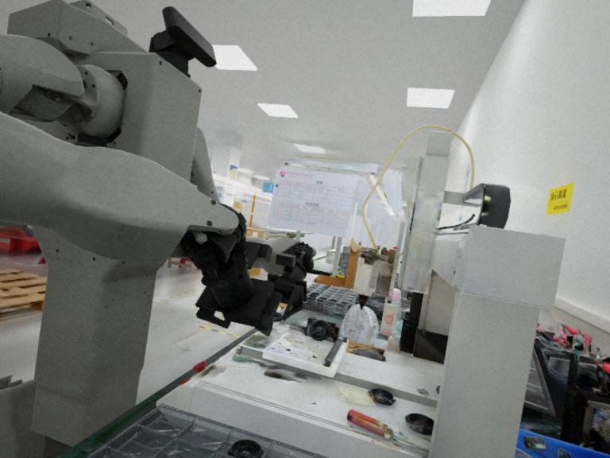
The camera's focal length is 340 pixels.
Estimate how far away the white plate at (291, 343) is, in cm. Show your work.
Actual size ≈ 15.5 cm
Edges: (278, 337), (343, 356)
Size in the image = √((343 - 278)² + (356 - 337)²) = 68 px
Depth = focal length · actual size / size in the image = 340 · 15.5 / 68 = 77.5 cm
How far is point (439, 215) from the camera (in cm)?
80.5
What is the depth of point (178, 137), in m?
0.822
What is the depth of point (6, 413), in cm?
87.3
